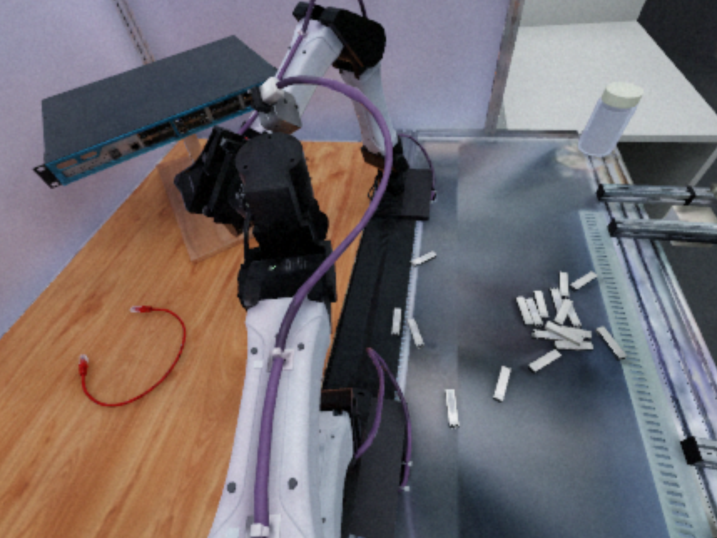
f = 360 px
What's the camera's distance to the dark grey network switch at pixel x=109, y=137?
~0.603 m
Not the pixel distance, the real one: how far is point x=550, y=147 from the dark grey network switch at pixel x=109, y=137?
~1.022 m
How much farther than point x=154, y=480 is point x=542, y=301 from the camera?
~0.133 m
